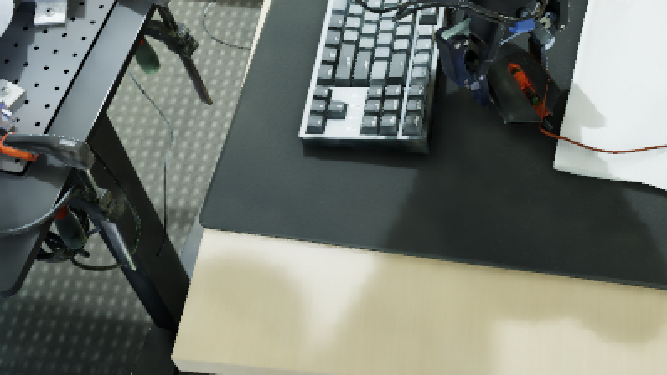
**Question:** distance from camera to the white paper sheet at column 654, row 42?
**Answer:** 1030 millimetres.

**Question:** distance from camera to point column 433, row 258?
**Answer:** 926 millimetres.

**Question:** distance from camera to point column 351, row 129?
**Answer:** 992 millimetres.

